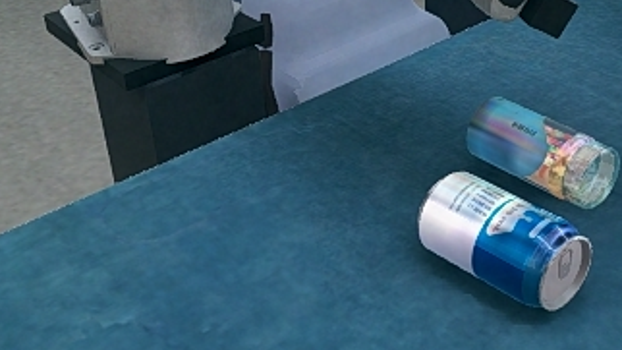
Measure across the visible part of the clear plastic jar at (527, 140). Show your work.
Physical size ≈ 5.3 cm
Opposite edges: (511, 173), (540, 114)
Apparent size = sqrt((540 - 511)^2 + (173 - 114)^2) = 66 px
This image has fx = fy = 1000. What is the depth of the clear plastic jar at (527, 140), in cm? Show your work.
Depth = focal length * physical size / apparent size = 1000 * 5.3 / 66 = 80.3 cm
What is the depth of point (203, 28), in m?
1.040
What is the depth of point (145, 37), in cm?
102.7
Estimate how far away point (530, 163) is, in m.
0.794
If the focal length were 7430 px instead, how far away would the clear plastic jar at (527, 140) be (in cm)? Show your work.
Depth = focal length * physical size / apparent size = 7430 * 5.3 / 66 = 596.7 cm
